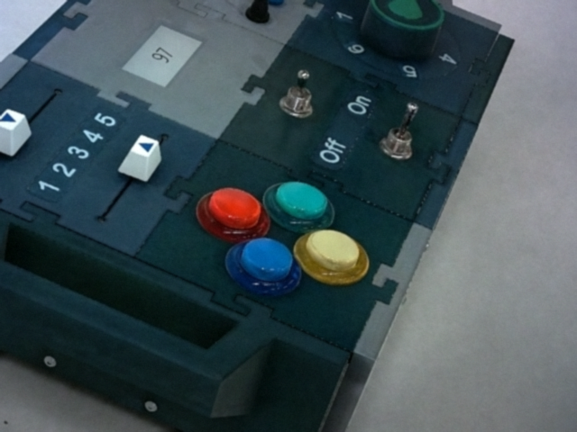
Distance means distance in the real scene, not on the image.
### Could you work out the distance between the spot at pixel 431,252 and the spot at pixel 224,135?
Somewhere around 161 mm.

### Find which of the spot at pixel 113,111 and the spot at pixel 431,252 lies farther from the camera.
Farther: the spot at pixel 431,252

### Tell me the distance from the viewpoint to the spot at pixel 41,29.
Roughly 727 mm.

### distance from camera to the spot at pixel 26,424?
The spot at pixel 26,424 sits about 636 mm away.

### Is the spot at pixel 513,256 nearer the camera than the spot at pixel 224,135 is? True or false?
False.

